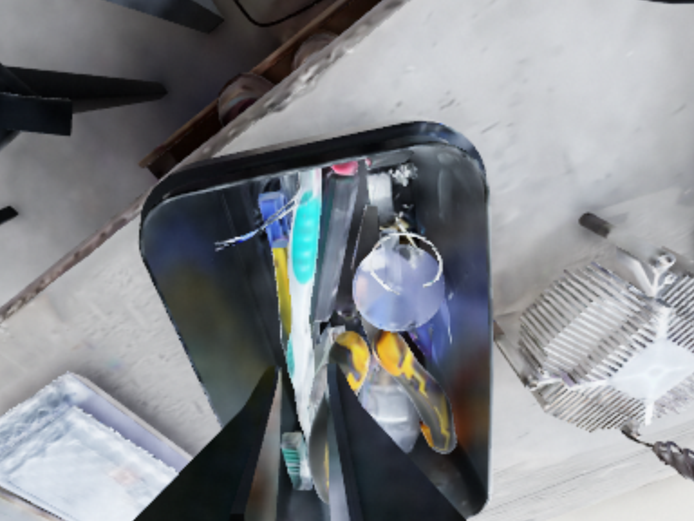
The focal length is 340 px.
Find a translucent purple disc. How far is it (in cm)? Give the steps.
Pixel: (384, 297)
Edges: (398, 232), (398, 330)
Span in the image = 330 - 232 = 98 px
True span ≈ 4.4 cm
Distance from the camera = focal length · true span / span in the image = 340 · 4.4 / 98 = 15.3 cm
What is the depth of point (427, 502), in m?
0.07
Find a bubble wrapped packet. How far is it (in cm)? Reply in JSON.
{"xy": [89, 467], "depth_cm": 19.2}
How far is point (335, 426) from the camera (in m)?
0.09
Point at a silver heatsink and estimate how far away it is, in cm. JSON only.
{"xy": [653, 293], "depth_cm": 13.6}
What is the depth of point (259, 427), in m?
0.09
